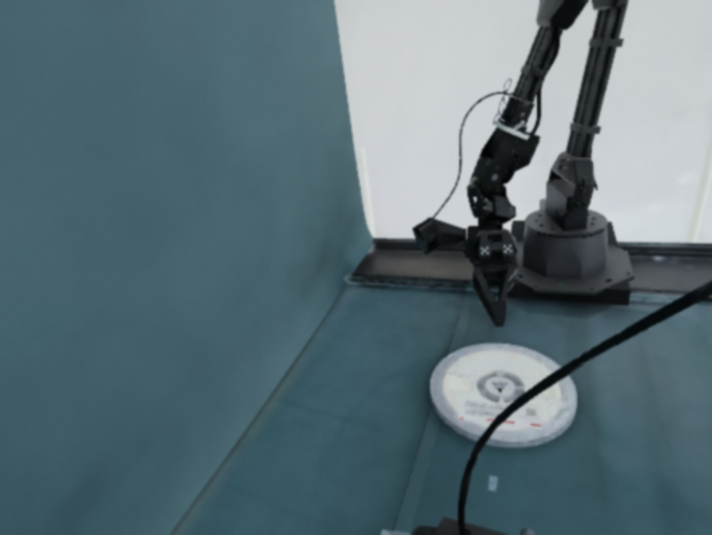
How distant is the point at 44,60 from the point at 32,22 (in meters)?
0.027

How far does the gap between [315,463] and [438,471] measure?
0.142 metres

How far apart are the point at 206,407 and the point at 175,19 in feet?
1.441

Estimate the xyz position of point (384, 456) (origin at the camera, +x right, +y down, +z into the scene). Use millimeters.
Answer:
(33, 221, 531)

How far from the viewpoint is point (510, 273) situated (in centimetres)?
64.1

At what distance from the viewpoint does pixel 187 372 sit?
1.707ft

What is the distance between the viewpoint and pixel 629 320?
0.694 meters

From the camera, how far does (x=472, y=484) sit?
0.485 m

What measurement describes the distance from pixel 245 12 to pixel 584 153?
1.724 feet

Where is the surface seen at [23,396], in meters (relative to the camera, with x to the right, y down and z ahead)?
(-0.259, 0.101, 0.351)

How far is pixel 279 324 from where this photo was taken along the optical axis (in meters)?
0.705

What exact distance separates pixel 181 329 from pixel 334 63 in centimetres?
59.1

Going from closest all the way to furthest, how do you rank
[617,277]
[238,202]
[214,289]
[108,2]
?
1. [108,2]
2. [214,289]
3. [238,202]
4. [617,277]

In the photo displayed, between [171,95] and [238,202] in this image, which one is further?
[238,202]

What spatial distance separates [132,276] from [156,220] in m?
0.064

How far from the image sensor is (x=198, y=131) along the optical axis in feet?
1.707

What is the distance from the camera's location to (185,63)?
496mm

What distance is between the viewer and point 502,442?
52.6 centimetres

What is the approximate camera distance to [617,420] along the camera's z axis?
0.534 metres

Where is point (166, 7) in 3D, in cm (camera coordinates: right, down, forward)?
(-19.6, -26.9, 46.8)

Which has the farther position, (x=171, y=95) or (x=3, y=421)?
(x=171, y=95)

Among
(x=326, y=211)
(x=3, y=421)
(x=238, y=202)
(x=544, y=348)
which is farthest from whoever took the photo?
(x=326, y=211)

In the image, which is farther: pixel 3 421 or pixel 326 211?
pixel 326 211
